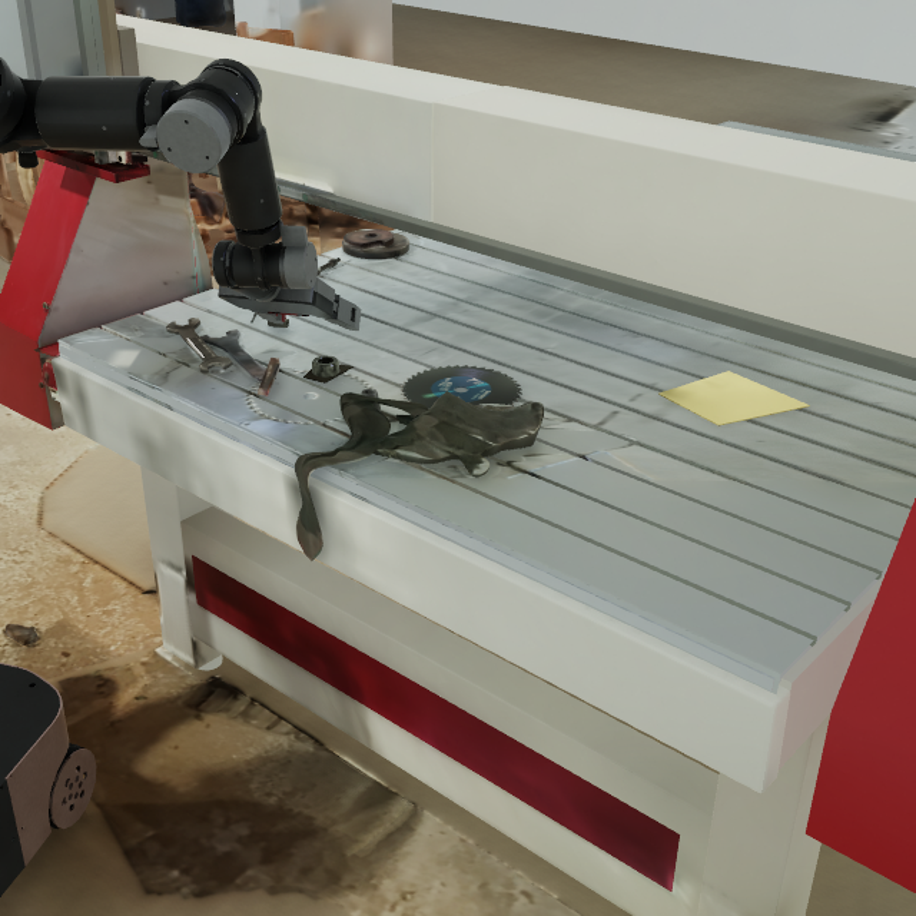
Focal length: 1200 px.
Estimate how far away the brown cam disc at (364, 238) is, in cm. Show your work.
True span ≈ 10.7 cm
Edge pixels: (343, 241), (393, 236)
Span in pixels = sqrt((393 - 343)^2 + (241 - 236)^2) = 50 px
Depth = focal length * true span / span in pixels = 1200 * 10.7 / 50 = 256.8 cm
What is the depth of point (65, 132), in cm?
134.7
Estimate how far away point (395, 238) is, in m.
2.54
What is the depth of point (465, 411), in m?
1.74
